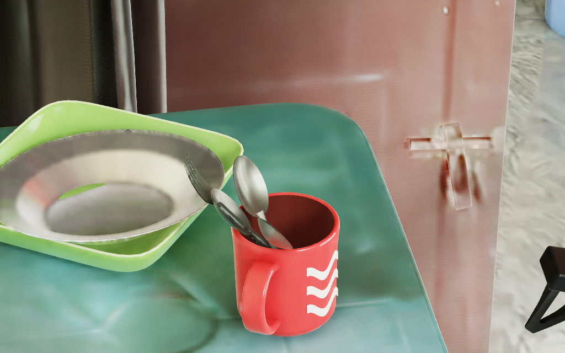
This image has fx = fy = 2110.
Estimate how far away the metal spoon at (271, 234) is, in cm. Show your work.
Actual size ~ 3.3 cm
Opposite edges: (257, 220), (286, 249)
Size in the image = sqrt((286 - 257)**2 + (249 - 220)**2) = 41 px
Depth = focal length * actual size / size in the image = 2110 * 3.3 / 41 = 169.8 cm
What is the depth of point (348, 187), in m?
1.890
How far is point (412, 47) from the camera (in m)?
2.414
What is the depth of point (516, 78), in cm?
341.6
